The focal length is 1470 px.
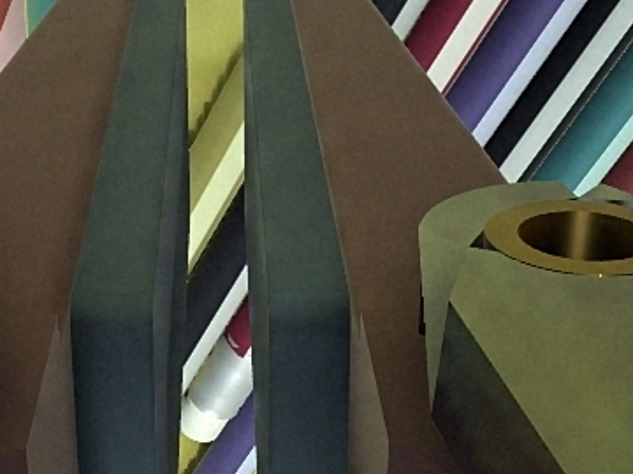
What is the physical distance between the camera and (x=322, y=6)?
3.67 inches

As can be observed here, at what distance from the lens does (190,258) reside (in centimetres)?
17.0

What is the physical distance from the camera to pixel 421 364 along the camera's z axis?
4.6 centimetres

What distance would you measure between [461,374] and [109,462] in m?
0.021

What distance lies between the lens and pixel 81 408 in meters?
0.054

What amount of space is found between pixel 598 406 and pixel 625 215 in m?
0.013

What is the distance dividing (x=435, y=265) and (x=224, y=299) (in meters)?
0.132

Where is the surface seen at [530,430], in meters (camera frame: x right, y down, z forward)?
(0.005, 0.004, 0.033)

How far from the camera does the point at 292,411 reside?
5.5 cm

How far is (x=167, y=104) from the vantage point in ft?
0.250

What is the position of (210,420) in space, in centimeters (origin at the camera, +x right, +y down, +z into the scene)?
(-1.4, 2.4, 18.8)

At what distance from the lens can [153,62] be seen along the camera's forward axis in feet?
0.274

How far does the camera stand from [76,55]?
8.2 cm

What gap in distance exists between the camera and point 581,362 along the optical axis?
3.6cm

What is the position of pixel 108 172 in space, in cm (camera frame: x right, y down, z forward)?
(-0.9, -0.3, 6.6)
